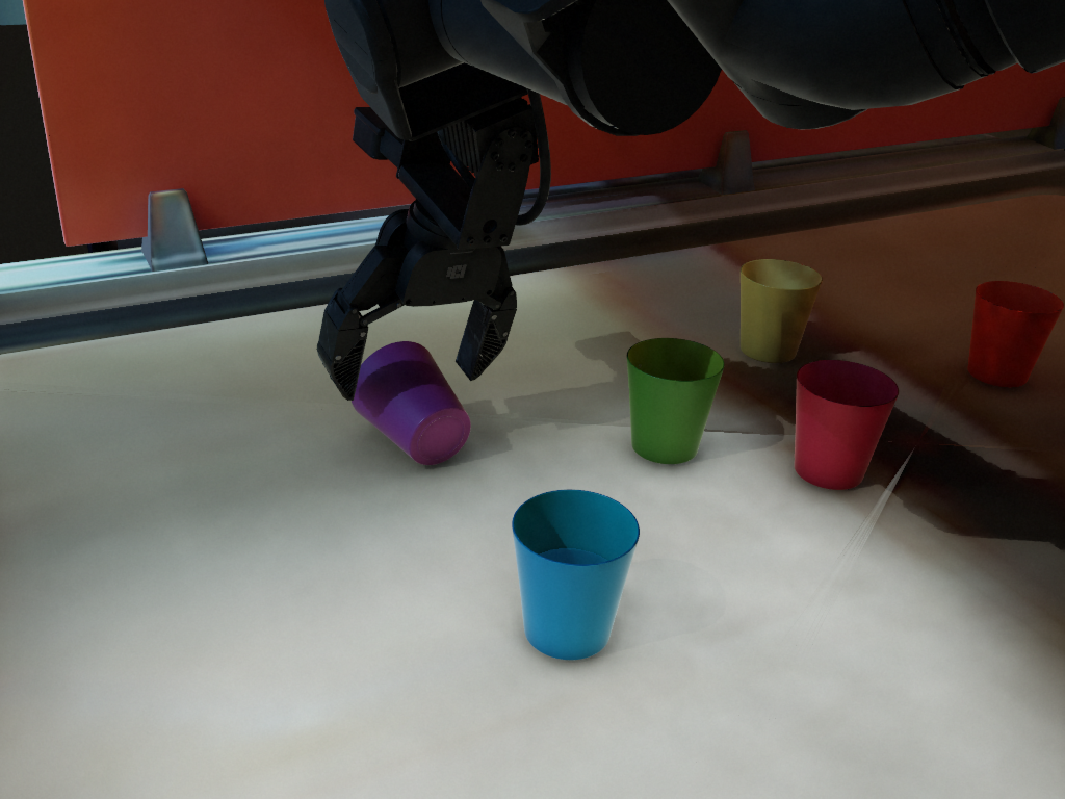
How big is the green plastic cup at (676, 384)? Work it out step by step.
Actual span ≈ 10.1 cm
Opposite edges: (676, 338), (676, 463)
Span in pixels = 463 − 338 = 125 px
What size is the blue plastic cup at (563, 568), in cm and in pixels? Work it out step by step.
Actual span ≈ 10.0 cm
Opposite edges: (539, 651), (586, 491)
Span in pixels = √((586 − 539)² + (651 − 491)²) = 167 px
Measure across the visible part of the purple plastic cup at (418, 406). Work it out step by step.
Actual span ≈ 10.2 cm
Opposite edges: (368, 356), (460, 449)
Span in pixels = √((460 − 368)² + (449 − 356)²) = 131 px
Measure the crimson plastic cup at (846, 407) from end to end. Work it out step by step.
Actual span ≈ 10.1 cm
Opposite edges: (844, 489), (848, 361)
Span in pixels = √((848 − 844)² + (489 − 361)²) = 128 px
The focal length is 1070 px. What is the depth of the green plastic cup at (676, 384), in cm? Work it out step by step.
Distance = focal length × actual span / span in pixels = 1070 × 10.1 / 125 = 86.5 cm
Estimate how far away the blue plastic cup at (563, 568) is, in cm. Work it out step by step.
Distance = focal length × actual span / span in pixels = 1070 × 10.0 / 167 = 64.1 cm
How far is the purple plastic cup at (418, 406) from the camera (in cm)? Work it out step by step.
Distance = focal length × actual span / span in pixels = 1070 × 10.2 / 131 = 83.3 cm
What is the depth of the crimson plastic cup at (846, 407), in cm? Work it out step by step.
Distance = focal length × actual span / span in pixels = 1070 × 10.1 / 128 = 84.4 cm
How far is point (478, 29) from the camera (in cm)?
54.7
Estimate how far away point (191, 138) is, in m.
1.003
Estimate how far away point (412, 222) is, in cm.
74.1
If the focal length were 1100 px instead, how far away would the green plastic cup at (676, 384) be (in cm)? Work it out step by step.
Distance = focal length × actual span / span in pixels = 1100 × 10.1 / 125 = 88.9 cm
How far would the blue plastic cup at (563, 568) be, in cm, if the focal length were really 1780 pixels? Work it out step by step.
Distance = focal length × actual span / span in pixels = 1780 × 10.0 / 167 = 106.6 cm
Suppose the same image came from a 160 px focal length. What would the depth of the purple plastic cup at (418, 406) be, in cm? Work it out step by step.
Distance = focal length × actual span / span in pixels = 160 × 10.2 / 131 = 12.5 cm
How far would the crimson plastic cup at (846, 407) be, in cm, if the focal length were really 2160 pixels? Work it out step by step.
Distance = focal length × actual span / span in pixels = 2160 × 10.1 / 128 = 170.4 cm
